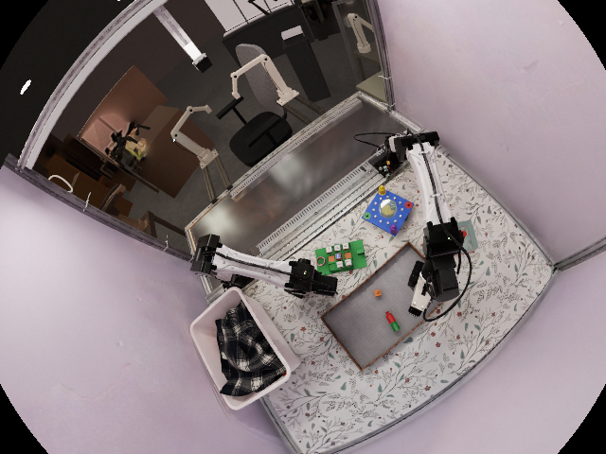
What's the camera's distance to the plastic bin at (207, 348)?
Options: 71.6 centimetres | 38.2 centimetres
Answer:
71.6 centimetres
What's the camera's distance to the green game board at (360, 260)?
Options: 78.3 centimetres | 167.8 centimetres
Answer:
78.3 centimetres
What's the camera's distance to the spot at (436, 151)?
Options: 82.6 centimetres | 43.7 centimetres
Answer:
82.6 centimetres
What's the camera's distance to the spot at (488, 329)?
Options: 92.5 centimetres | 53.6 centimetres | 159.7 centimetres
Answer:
53.6 centimetres
